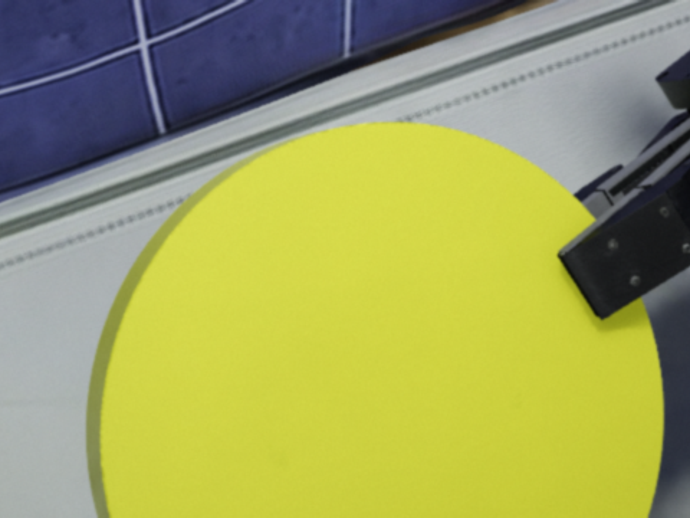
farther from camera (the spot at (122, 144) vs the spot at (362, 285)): spot at (122, 144)
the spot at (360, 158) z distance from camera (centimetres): 53.7
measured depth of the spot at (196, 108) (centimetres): 82.0
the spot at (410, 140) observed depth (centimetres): 54.4
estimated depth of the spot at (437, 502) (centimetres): 54.7
